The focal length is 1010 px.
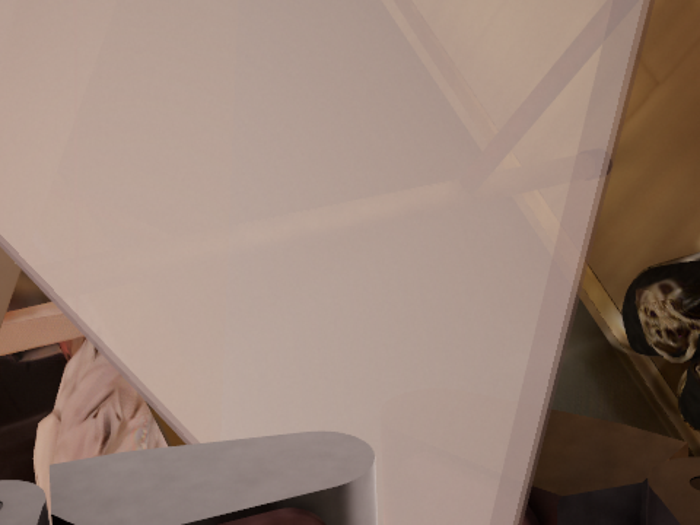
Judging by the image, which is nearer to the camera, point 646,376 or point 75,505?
point 75,505

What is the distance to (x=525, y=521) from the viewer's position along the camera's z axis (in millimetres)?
155

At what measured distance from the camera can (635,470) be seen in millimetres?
159

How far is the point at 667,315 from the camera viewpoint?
0.891 metres

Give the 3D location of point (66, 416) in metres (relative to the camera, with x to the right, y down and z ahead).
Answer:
(-0.330, 0.179, 1.191)

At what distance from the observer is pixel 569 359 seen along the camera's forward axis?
3.282 feet

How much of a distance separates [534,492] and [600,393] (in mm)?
870

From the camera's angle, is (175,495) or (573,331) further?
(573,331)

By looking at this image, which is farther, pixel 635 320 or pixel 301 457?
pixel 635 320

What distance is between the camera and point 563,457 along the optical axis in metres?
0.164

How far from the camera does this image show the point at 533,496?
6.15 inches

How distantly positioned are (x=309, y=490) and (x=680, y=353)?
80.6 cm

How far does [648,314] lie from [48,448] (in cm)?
70.5

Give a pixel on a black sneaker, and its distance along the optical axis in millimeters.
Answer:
(691,292), 873 millimeters

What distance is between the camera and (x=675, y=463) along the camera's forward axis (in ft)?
0.517

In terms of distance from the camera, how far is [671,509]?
144mm

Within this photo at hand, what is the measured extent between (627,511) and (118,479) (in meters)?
0.081

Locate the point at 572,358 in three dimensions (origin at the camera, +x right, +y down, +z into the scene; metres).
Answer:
(0.223, 0.096, 1.003)
